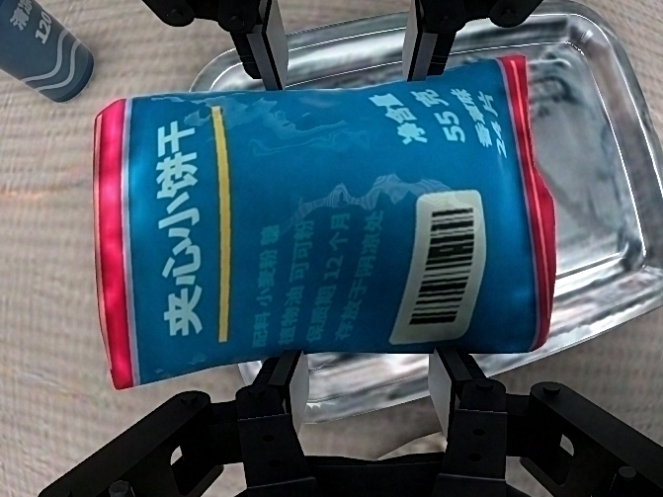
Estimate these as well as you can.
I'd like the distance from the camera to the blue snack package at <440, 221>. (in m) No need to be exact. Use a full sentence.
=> From where the picture was taken, the blue snack package at <440, 221> is about 0.12 m away.
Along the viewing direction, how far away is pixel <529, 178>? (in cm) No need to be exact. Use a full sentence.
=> The depth of pixel <529, 178> is 14 cm.
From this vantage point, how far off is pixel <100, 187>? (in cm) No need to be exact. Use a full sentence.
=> The estimated depth of pixel <100, 187> from the camera is 16 cm.
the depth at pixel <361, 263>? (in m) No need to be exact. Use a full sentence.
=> Measured from the camera, pixel <361, 263> is 0.12 m away.
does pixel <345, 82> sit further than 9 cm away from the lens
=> Yes.
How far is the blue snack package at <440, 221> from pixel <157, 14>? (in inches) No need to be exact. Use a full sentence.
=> The distance separating the blue snack package at <440, 221> and pixel <157, 14> is roughly 4 in.
